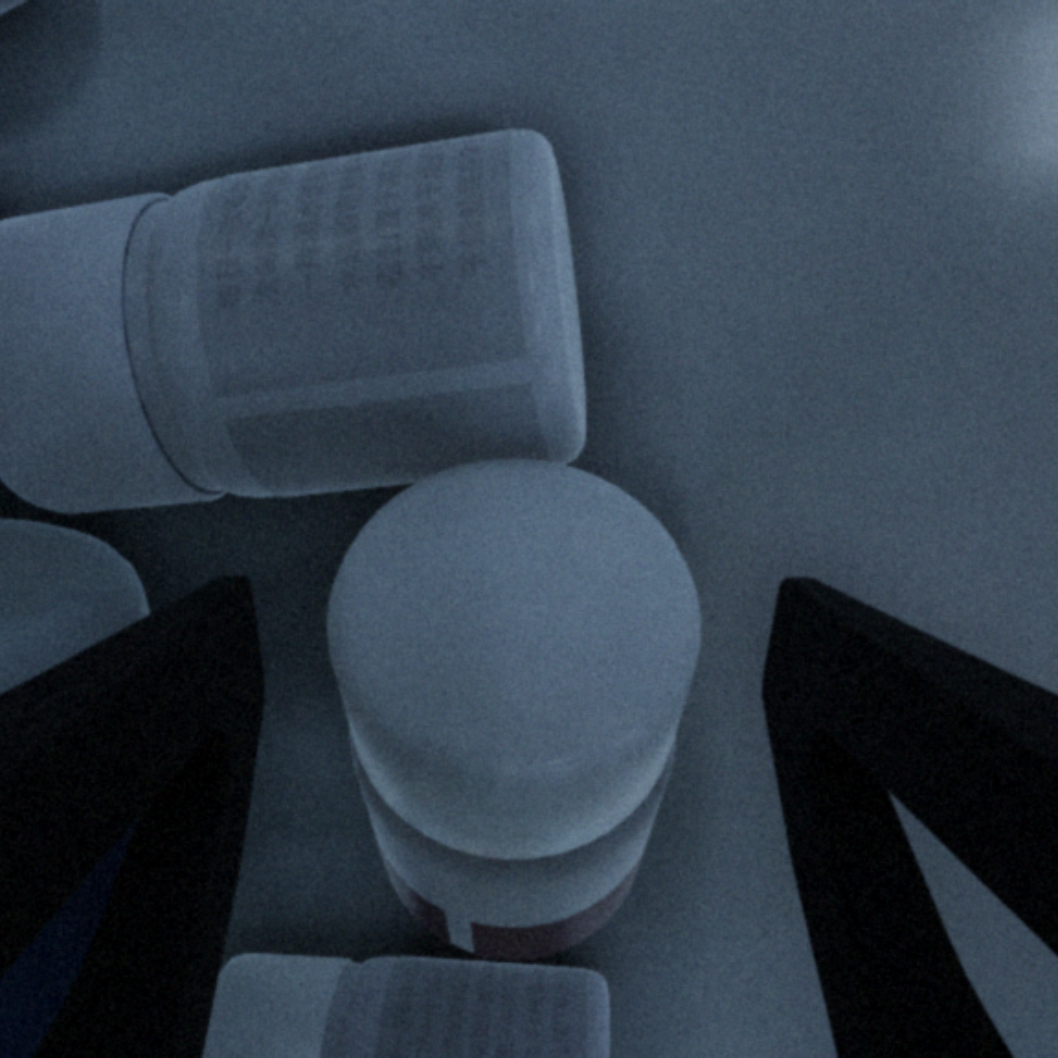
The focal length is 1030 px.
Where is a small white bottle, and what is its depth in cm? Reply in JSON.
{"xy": [401, 318], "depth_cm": 8.2}
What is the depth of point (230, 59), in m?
0.104
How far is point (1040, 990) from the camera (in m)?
0.144
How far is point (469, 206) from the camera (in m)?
0.082
